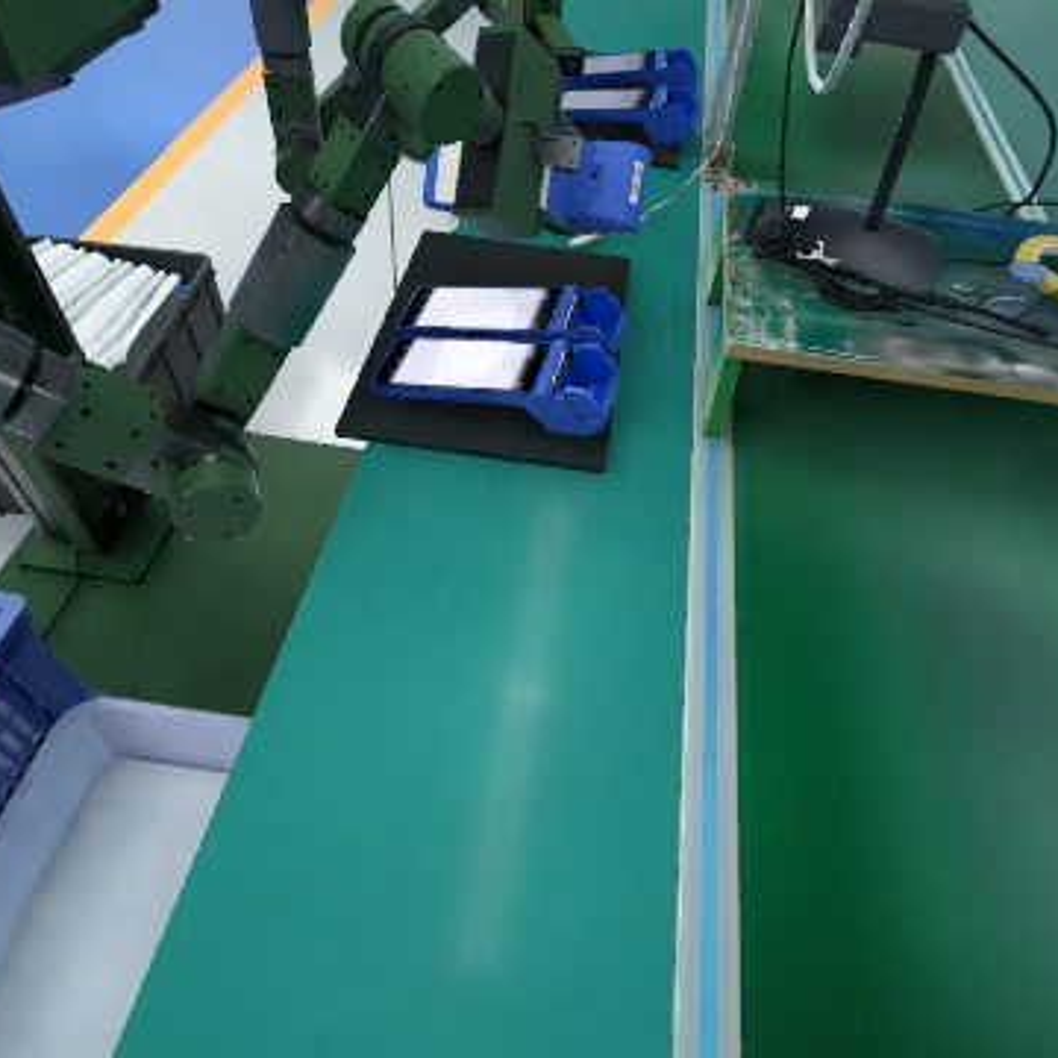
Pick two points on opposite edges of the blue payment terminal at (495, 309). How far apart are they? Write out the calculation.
Physical span ≈ 22.9 cm
Endpoints: (409, 299), (625, 326)
Span in the image = √((625 - 409)² + (326 - 299)²) = 218 px
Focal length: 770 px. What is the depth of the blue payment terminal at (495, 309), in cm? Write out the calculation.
Depth = focal length × physical span / span in the image = 770 × 22.9 / 218 = 80.9 cm
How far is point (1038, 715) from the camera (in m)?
0.593
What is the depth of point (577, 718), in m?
0.556
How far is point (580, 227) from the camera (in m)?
0.788
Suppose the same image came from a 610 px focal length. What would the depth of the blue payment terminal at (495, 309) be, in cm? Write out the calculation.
Depth = focal length × physical span / span in the image = 610 × 22.9 / 218 = 64.1 cm
